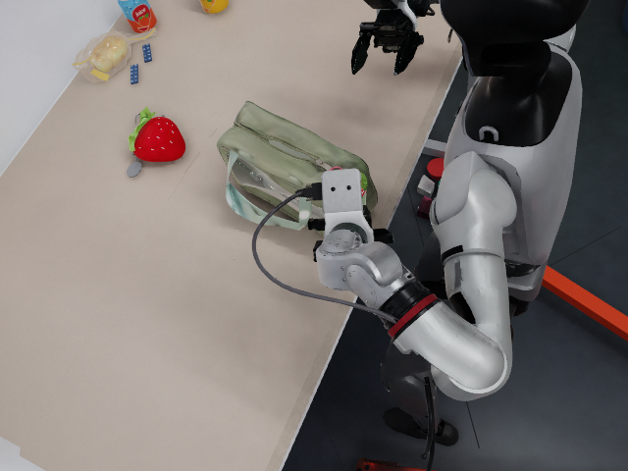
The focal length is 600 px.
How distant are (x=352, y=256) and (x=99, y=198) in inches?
25.80

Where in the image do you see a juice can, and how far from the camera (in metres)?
(134,8), 1.273 metres

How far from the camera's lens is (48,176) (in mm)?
1172

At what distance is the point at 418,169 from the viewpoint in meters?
1.95

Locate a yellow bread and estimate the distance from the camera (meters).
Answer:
(105,64), 1.252 meters

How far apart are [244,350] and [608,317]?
3.373ft

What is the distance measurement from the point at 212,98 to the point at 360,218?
22.96 inches

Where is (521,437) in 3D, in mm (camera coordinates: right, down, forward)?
(520, 505, 1510)

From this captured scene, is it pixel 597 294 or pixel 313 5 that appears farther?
pixel 597 294

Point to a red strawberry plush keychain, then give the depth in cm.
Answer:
[150, 145], 110.0 cm

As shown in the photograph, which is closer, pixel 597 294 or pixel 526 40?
pixel 526 40

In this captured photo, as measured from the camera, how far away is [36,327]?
3.300ft

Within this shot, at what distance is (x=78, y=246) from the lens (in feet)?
3.52

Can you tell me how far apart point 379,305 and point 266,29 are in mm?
834

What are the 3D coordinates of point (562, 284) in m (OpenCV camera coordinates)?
(0.647, 0.126, 1.571)

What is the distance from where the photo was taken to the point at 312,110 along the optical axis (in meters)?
1.14

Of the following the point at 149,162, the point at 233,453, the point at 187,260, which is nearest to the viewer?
the point at 233,453

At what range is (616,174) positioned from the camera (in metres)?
1.82

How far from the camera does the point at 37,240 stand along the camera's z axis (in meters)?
1.10

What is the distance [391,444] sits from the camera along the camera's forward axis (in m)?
1.55
